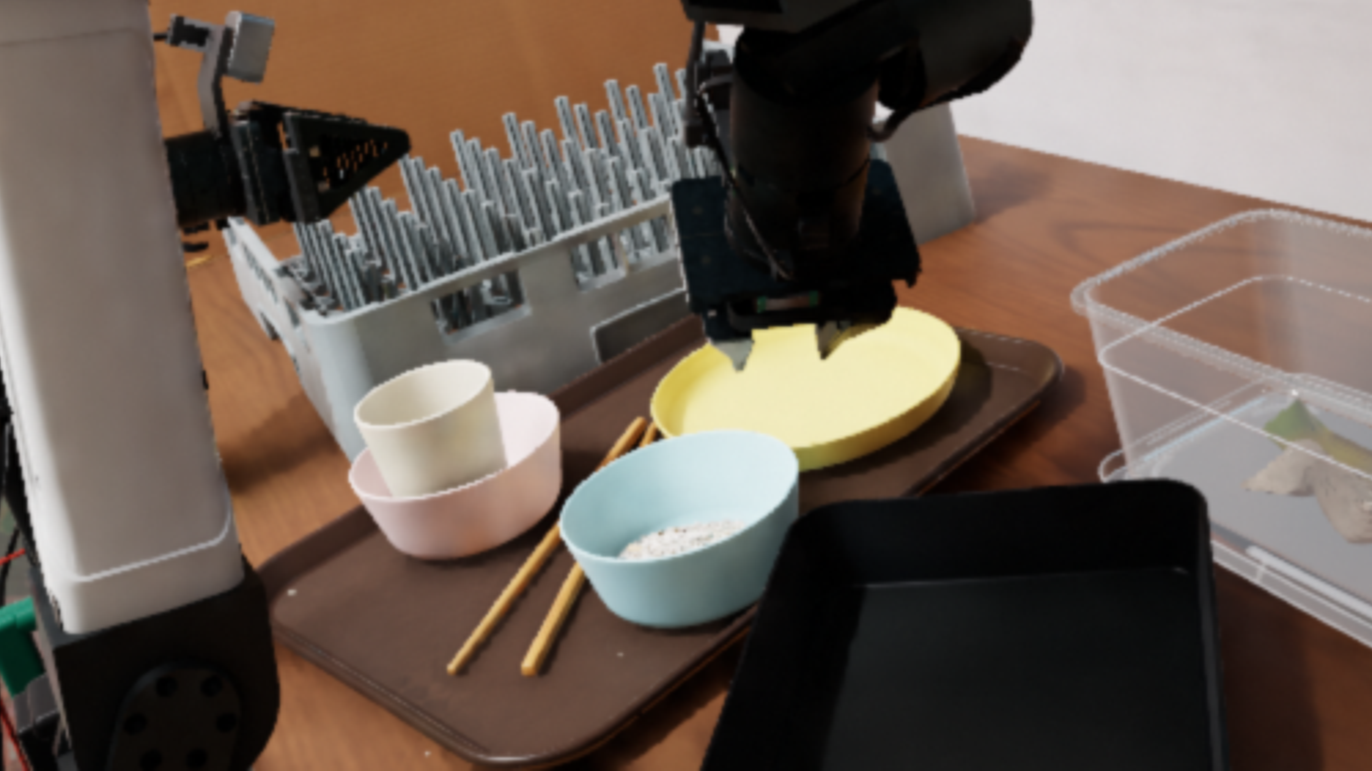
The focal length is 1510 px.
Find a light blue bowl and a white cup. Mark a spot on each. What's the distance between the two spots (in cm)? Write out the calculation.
Light blue bowl: pixel (662, 594), depth ≈ 68.7 cm
White cup: pixel (451, 443), depth ≈ 78.8 cm
Difference across the image ≈ 12.9 cm
Depth difference = 78.8 − 68.7 = 10.1 cm
Total distance = √(difference across the image² + depth difference²) = √(12.9² + 10.1²) = 16.4 cm
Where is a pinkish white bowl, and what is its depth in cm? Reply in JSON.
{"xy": [423, 525], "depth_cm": 79.7}
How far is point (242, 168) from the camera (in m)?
0.933
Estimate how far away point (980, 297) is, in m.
1.003
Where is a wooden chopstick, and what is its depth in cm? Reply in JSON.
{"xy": [550, 539], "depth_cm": 80.0}
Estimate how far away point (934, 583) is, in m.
0.696
